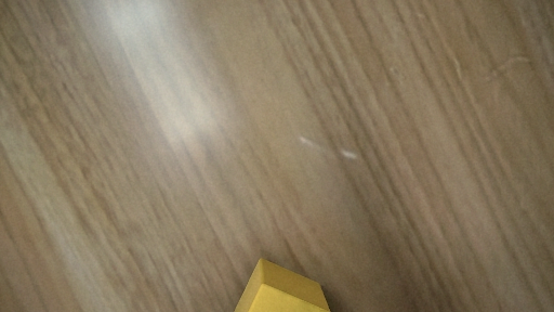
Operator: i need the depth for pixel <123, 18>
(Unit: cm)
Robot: Around 16.2 cm.
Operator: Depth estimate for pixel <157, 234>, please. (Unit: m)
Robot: Around 0.172 m.
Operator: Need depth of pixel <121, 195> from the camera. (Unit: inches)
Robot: Around 6.7 in.
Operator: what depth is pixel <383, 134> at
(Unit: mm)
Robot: Around 173 mm.
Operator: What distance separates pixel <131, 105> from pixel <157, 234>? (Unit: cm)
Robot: Around 5.0 cm.
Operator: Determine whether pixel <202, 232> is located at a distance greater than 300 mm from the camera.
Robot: No.
